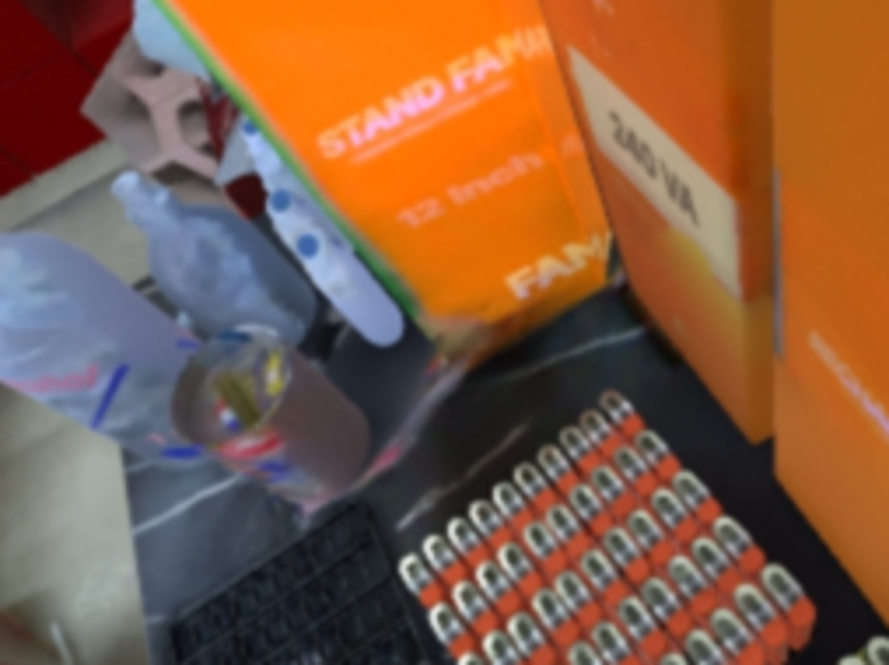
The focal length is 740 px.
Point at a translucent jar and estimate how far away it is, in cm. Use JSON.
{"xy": [271, 390], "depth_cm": 37.6}
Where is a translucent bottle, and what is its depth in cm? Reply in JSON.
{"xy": [222, 257], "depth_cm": 42.3}
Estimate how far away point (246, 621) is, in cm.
39.0
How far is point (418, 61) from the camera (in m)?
0.293
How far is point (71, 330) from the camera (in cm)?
36.0
